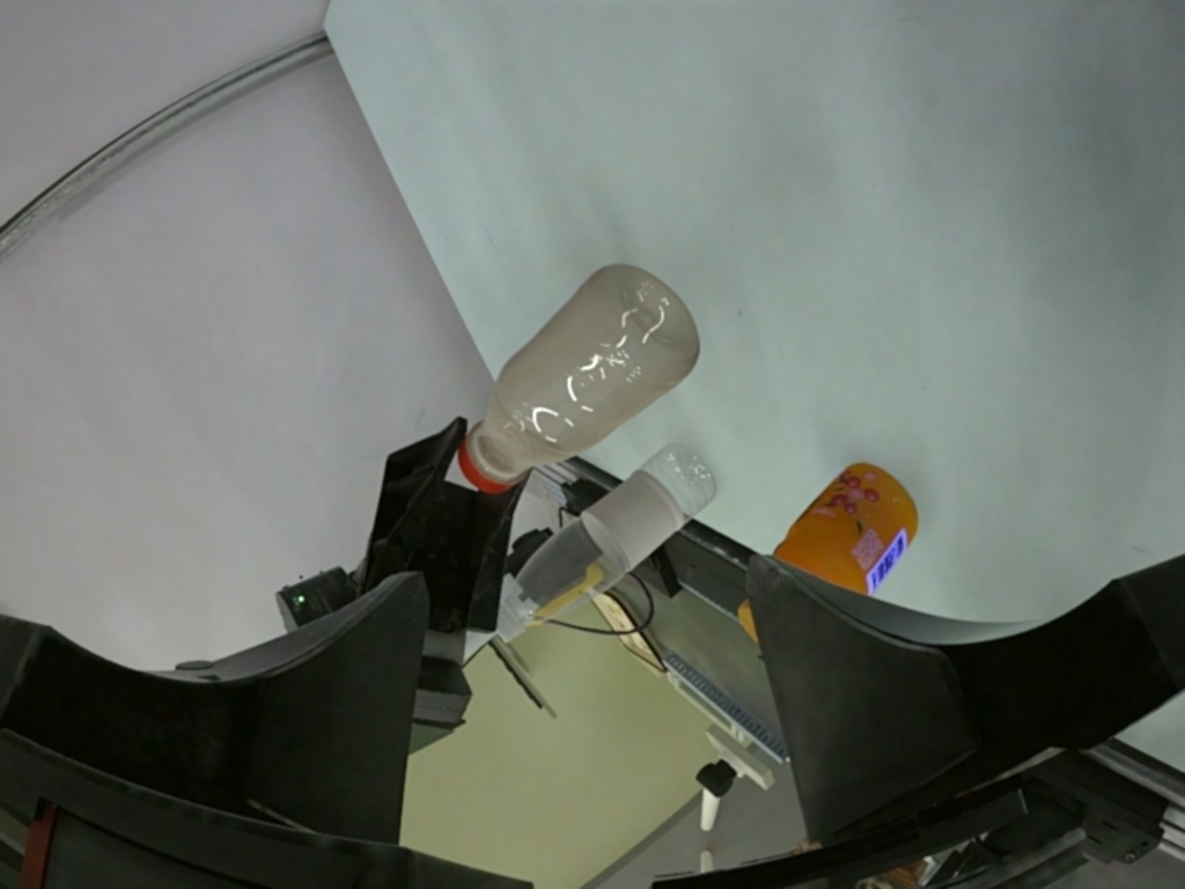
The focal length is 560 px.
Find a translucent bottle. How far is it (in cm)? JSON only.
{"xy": [581, 345], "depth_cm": 21.2}
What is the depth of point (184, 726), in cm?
4.9
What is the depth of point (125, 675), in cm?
4.1
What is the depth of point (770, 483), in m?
0.421
